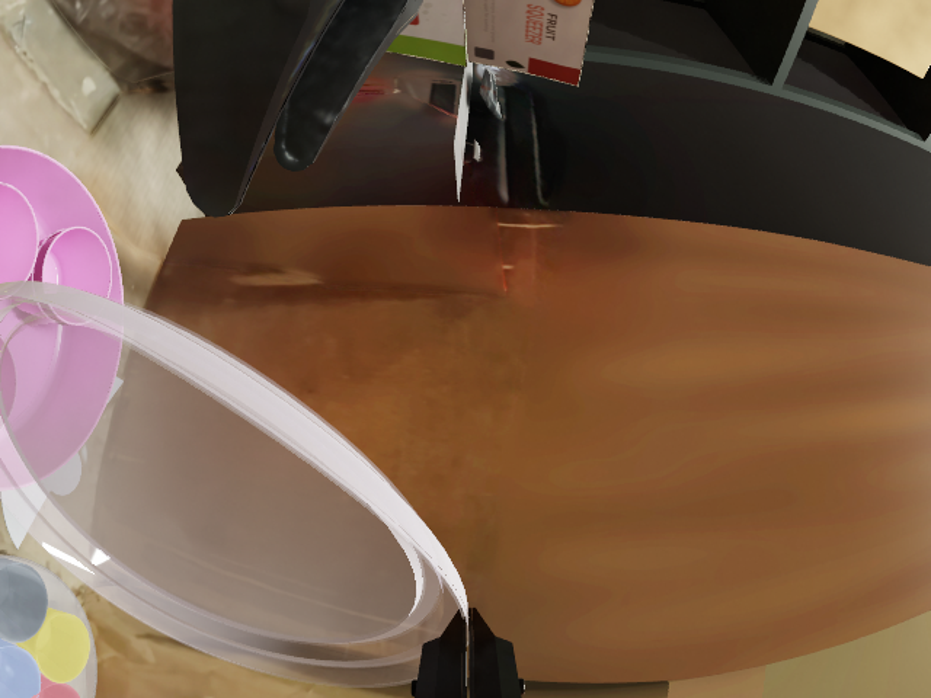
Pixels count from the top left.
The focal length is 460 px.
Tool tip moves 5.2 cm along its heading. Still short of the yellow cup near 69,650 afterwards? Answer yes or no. Yes.
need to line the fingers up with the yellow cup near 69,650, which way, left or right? left
